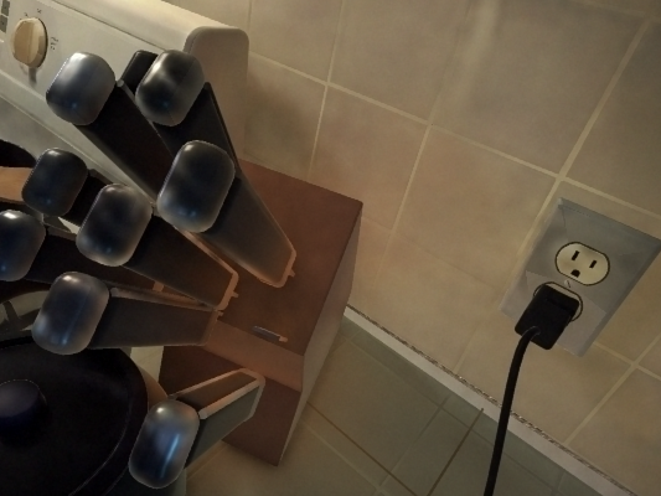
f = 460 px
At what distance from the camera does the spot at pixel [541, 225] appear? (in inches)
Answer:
Roughly 14.6 inches from the viewpoint.
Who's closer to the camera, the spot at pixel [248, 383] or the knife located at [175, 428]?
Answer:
The nearer one is the knife located at [175, 428].
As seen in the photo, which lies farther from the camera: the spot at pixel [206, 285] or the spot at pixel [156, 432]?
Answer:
The more distant is the spot at pixel [206, 285].
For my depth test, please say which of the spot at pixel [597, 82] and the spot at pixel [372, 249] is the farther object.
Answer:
It's the spot at pixel [372, 249].
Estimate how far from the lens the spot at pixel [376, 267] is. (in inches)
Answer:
The camera is 19.2 inches from the spot at pixel [376, 267].
